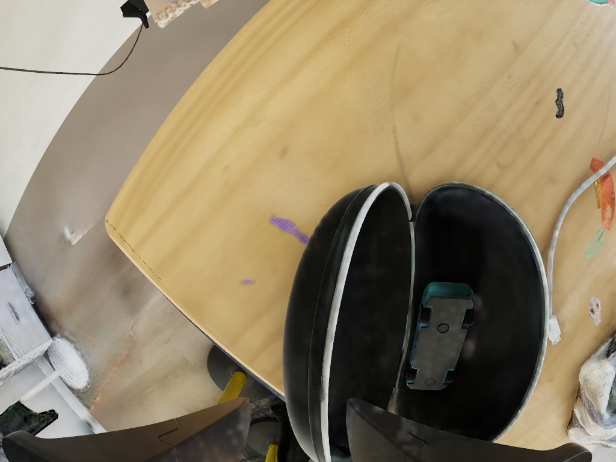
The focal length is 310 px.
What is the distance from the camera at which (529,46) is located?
12.7 cm

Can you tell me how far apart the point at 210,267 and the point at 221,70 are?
0.366 ft

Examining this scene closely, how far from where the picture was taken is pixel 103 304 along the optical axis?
4.210ft

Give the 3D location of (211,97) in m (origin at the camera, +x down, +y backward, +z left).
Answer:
(-0.073, -0.153, 0.053)

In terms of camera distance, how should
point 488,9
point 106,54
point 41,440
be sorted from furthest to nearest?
point 106,54, point 488,9, point 41,440

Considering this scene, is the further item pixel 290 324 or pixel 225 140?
pixel 225 140

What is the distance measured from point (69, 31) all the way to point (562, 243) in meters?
2.012

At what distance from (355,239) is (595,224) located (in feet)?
0.588

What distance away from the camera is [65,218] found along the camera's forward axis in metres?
1.227

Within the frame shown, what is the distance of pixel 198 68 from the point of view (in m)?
1.042

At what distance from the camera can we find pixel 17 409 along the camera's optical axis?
2.928ft

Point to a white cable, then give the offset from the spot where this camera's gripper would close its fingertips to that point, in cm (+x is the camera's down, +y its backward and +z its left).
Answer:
(552,330), offset (0.2, -5.1, -16.1)

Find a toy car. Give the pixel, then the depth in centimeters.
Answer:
(437, 308), 13.6 centimeters

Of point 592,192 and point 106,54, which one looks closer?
point 592,192

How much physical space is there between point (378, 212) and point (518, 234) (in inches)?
2.69

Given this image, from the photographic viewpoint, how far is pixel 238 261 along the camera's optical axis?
16.7cm

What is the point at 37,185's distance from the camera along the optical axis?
1.220 metres

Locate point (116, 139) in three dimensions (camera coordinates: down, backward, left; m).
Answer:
(-0.398, -1.127, 0.836)

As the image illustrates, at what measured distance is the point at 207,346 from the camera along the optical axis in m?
1.249
